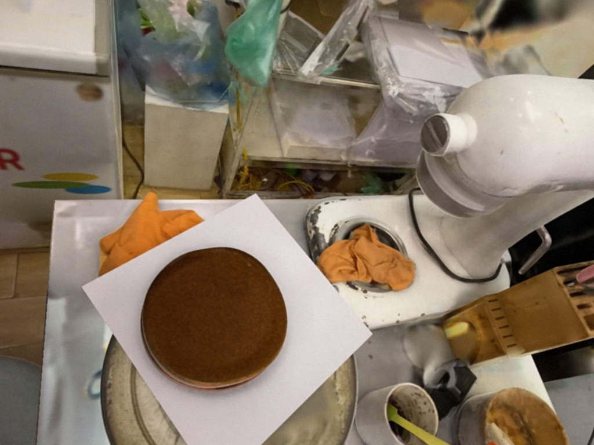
Need depth of the black angular block @ (442, 382) from the camera.
A: 61.8 cm
B: 43.3 cm
A
As seen in the photo, which lies farther from the camera: the orange cloth @ (360, 249) or the clear plastic strip @ (334, 42)?
A: the orange cloth
B: the clear plastic strip
B
How far away does the pale box @ (181, 130) sit from the point where this was shot?
A: 129.6 cm
B: 234.8 cm
C: 71.5 cm
A
Is pixel (223, 400) more than 30 cm from where the picture was taken?
A: Yes
B: No
A
